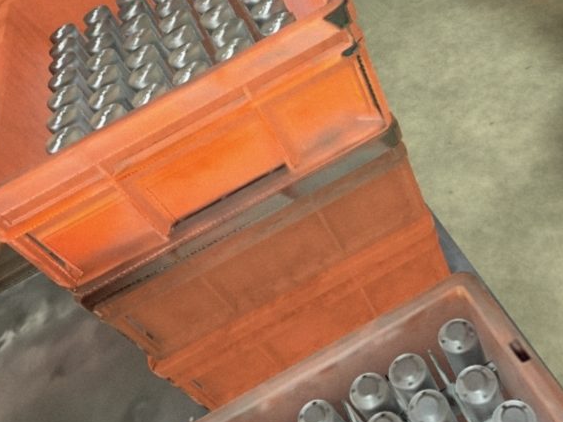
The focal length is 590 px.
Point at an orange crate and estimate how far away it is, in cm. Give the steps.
Position in the image: (230, 277)
Edge pixels: (117, 330), (409, 162)
Size in pixels = √((409 - 117)² + (330 - 162)²) = 337 px
True size ≈ 29.9 cm
Distance = focal length × true size / size in pixels = 590 × 29.9 / 337 = 52.3 cm
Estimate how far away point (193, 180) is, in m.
0.47
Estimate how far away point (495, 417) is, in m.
0.46
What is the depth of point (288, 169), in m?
0.48
